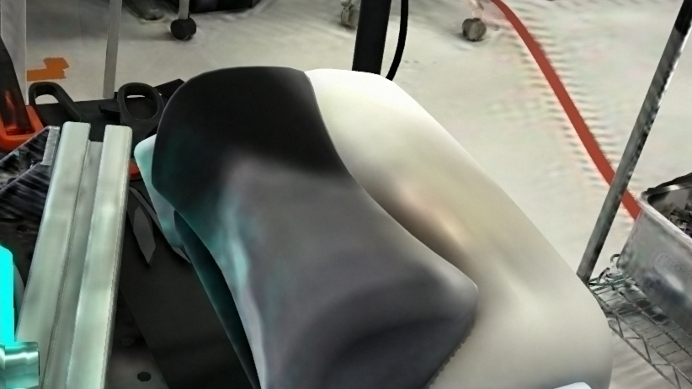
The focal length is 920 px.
[request] If you measured from the camera, would the point at (x=398, y=340) or the point at (x=677, y=211) be closer?
1: the point at (x=398, y=340)
2: the point at (x=677, y=211)
[reply] 1
[request] Could you estimate how far the point at (x=258, y=360) is from the camera?
1: 0.29 meters
2: 0.15 meters
[reply] 1
[request] The point at (x=256, y=128) is how far from the camera?
1: 0.33 meters
2: 0.62 meters
3: 0.17 meters
[reply] 1
[request] Need to know if the point at (x=339, y=161) is further from the camera than the point at (x=616, y=283).
1: Yes
2: No
[reply] 2
